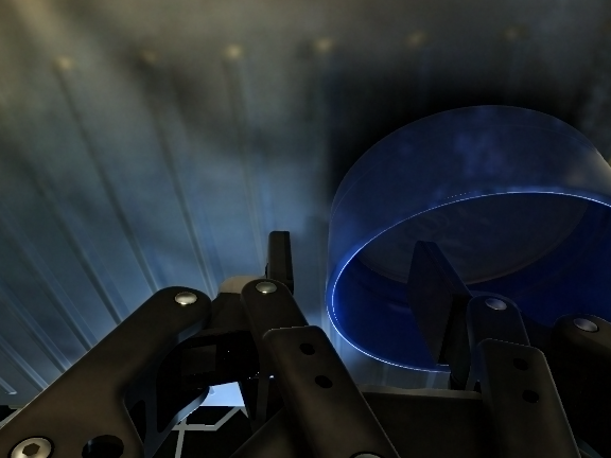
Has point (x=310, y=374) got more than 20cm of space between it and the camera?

no

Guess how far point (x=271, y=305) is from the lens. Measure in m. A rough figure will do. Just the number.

0.11

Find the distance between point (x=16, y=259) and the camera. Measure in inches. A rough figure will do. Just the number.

10

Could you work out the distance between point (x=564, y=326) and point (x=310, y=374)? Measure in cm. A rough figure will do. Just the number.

7

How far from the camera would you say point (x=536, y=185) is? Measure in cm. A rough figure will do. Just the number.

14

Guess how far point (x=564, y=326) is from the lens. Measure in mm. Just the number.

122

